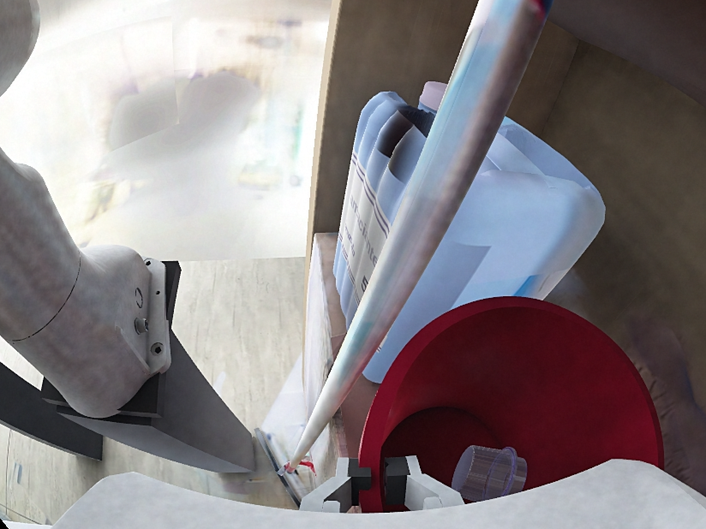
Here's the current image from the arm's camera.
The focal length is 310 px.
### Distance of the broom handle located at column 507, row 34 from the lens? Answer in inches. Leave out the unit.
2.4

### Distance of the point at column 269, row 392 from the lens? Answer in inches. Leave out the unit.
41.5

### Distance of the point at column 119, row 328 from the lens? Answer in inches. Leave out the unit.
8.4

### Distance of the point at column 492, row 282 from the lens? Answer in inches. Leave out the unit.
7.5

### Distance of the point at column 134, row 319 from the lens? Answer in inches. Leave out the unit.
10.2

